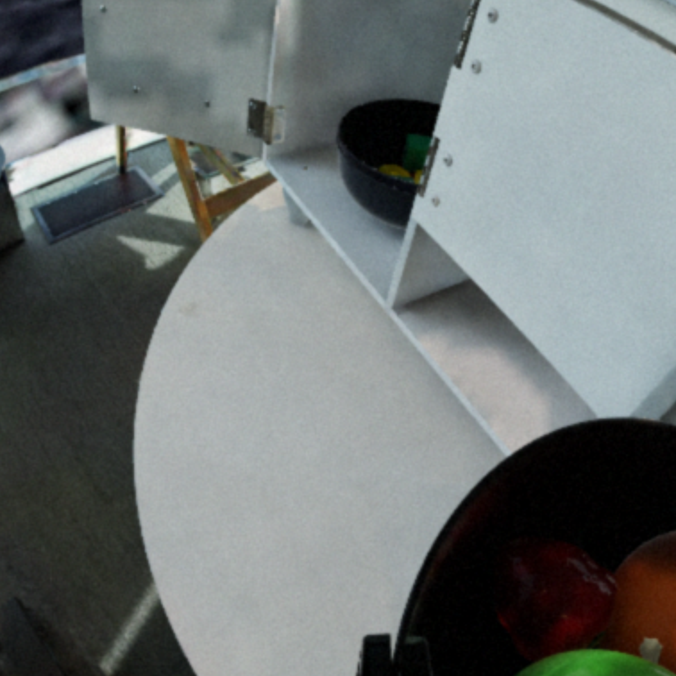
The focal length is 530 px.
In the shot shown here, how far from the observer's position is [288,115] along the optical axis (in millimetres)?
537

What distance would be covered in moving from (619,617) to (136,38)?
0.64 m

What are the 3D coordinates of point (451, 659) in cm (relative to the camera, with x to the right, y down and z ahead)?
(3.6, 11.0, 15.6)

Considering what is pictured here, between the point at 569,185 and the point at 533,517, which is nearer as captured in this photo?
the point at 533,517

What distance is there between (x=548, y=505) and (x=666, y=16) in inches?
7.92

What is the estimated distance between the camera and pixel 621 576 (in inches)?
5.73

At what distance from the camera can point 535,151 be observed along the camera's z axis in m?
0.25

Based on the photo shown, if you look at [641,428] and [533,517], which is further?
[533,517]

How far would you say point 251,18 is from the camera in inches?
18.01

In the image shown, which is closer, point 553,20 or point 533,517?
point 533,517

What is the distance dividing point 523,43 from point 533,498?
0.21 meters

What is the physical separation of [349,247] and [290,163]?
0.488 ft

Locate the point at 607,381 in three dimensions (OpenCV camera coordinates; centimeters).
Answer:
(14.2, 2.4, 25.8)

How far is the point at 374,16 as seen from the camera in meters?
0.49

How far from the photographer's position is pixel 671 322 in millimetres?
211

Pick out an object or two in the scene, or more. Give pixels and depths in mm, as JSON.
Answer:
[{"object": "red fruit", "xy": [578, 594], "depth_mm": 140}, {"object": "black bowl", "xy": [388, 206], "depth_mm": 464}]

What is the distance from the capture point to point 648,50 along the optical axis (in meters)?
0.17

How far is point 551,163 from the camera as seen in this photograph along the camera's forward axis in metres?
0.24
